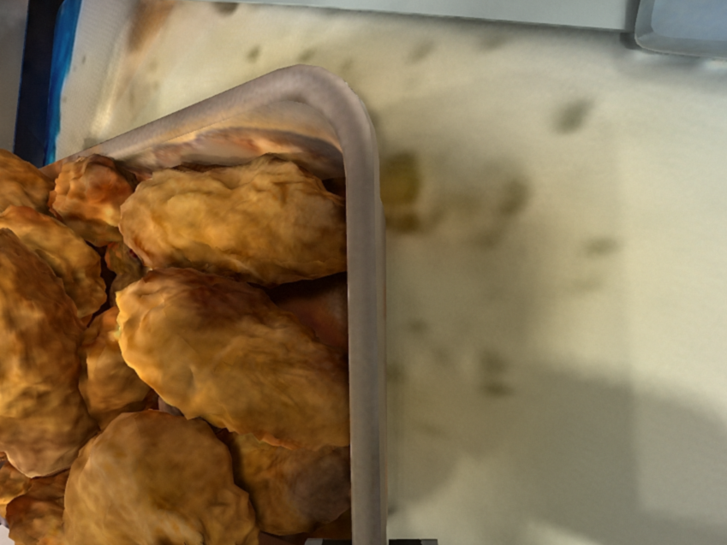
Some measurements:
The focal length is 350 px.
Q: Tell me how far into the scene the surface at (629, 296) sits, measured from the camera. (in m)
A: 0.103m
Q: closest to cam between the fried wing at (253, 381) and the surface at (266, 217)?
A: the fried wing at (253, 381)
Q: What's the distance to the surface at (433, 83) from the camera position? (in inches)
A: 5.5in
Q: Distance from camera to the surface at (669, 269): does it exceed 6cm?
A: yep
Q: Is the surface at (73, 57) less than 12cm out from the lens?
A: nope
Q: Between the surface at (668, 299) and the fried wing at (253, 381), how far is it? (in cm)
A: 12.9cm
